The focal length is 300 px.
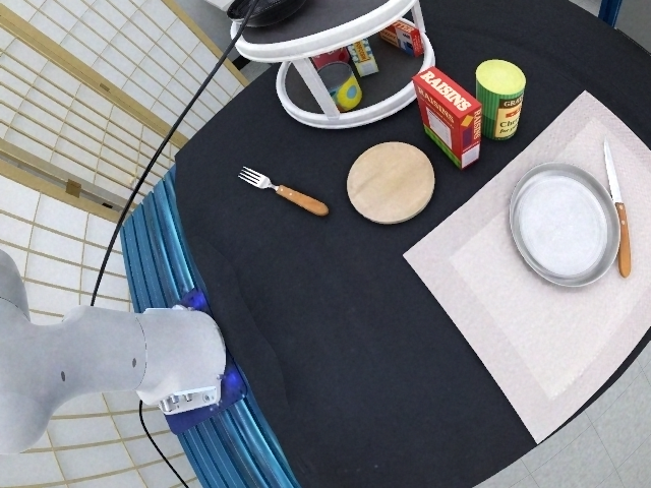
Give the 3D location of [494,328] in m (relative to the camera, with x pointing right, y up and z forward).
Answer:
(0.201, -0.101, 0.309)

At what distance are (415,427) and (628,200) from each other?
0.425 meters

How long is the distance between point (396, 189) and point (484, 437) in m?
0.345

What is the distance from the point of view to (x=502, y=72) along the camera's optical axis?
285mm

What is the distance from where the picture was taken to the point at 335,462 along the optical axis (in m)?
0.333

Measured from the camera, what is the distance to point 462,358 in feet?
1.039

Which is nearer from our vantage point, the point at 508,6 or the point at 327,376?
the point at 327,376

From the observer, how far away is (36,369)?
0.510 feet

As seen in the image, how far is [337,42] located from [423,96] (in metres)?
0.121

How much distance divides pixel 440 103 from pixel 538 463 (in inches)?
50.08

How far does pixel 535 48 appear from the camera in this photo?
0.370m

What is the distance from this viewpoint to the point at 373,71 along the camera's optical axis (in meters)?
0.455

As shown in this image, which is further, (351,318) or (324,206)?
(324,206)

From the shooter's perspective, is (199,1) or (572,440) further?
(199,1)

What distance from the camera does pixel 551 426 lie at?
0.797ft

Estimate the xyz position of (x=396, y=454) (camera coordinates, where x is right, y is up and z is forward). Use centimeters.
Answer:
(9.0, -26.7, 30.9)

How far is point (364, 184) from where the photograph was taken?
417 millimetres
